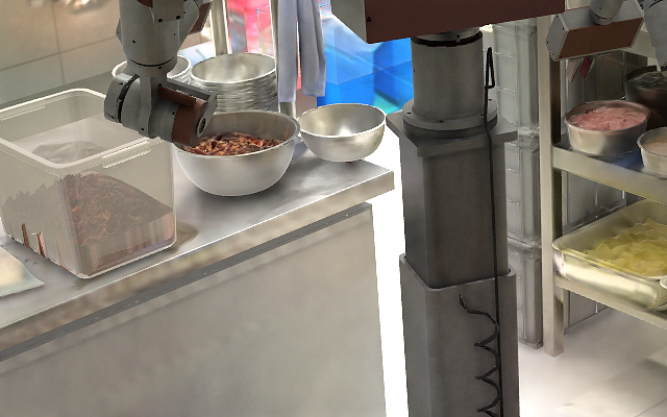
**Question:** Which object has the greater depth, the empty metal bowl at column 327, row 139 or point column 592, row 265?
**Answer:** Point column 592, row 265

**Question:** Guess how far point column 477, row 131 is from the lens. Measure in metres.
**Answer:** About 2.11m

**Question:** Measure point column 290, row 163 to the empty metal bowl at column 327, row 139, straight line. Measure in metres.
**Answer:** About 0.12m

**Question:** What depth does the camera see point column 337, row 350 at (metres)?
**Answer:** About 2.79m

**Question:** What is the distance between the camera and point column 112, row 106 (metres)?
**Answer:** About 2.26m

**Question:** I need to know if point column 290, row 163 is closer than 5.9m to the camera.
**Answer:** Yep

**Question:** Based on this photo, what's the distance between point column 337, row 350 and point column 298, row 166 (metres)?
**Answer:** About 0.35m

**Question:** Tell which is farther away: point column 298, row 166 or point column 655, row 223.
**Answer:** Point column 655, row 223

